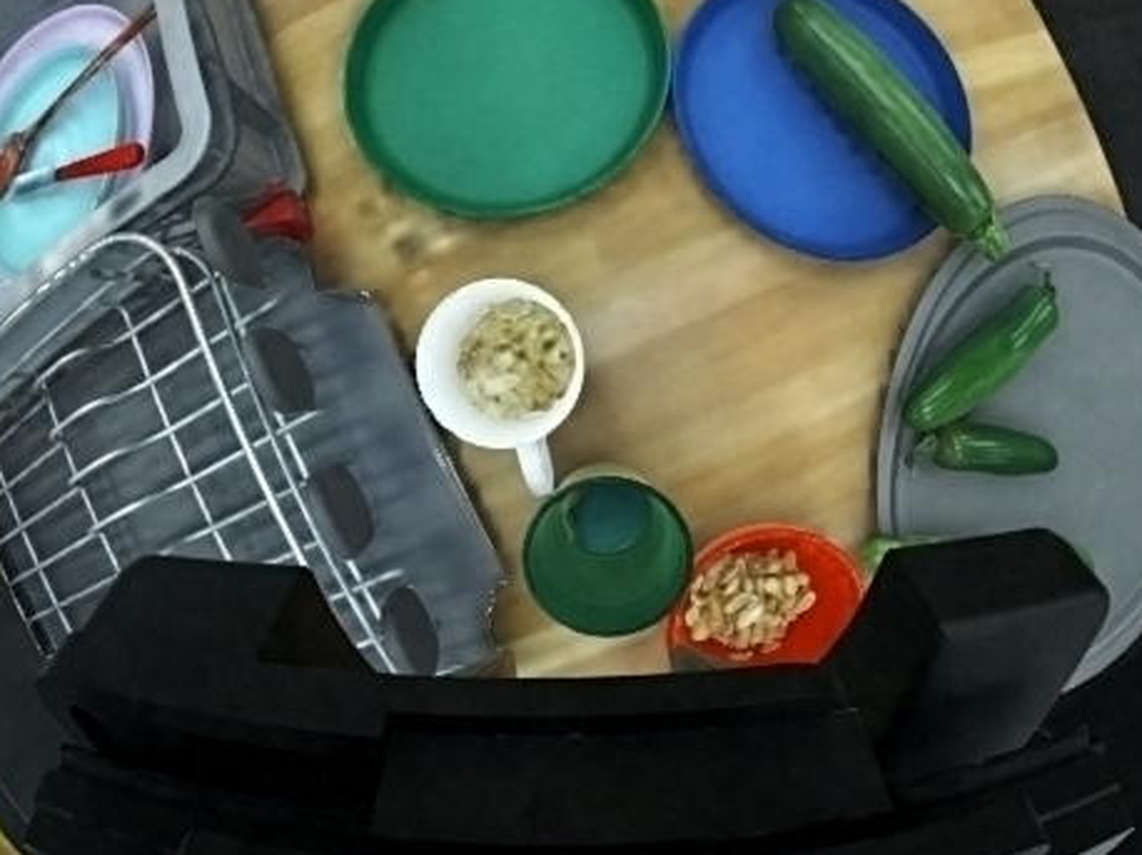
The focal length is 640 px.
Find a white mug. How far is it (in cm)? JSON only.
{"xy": [442, 345], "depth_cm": 30.3}
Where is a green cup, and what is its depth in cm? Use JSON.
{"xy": [649, 569], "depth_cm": 31.9}
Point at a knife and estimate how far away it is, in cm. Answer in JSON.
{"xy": [118, 155], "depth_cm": 30.8}
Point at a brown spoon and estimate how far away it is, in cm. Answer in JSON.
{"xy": [8, 155], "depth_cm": 33.8}
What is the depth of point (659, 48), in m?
0.324
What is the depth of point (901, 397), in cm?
34.0
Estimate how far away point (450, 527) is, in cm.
34.0
